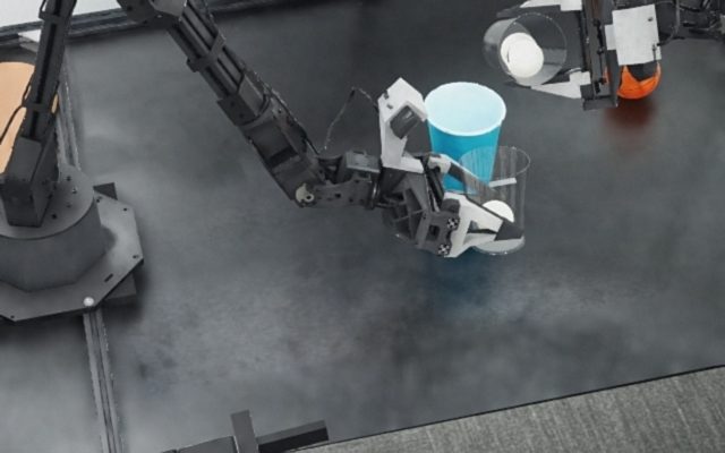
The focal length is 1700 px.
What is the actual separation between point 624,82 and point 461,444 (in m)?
0.804

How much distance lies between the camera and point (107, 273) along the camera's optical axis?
5.973 ft

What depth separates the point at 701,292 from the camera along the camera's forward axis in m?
1.816

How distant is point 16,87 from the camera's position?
2.061 m

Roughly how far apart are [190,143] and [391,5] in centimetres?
36.2

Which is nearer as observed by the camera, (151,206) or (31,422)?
(31,422)

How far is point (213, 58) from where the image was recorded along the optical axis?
1.619 meters

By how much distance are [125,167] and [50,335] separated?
0.898ft

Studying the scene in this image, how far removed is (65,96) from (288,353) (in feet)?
1.633

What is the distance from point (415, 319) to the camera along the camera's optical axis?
1.797 m

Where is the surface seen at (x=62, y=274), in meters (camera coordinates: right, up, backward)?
(-0.318, -0.051, -1.799)

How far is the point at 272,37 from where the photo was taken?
7.099ft

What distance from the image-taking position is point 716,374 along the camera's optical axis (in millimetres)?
2712

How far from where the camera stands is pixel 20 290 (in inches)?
71.10

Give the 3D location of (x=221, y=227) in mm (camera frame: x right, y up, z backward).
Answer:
(-159, -1, -1910)

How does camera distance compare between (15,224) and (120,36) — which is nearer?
(15,224)

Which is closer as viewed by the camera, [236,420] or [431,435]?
[236,420]

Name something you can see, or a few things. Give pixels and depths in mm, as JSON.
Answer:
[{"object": "white ball", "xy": [522, 60], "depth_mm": 1775}]
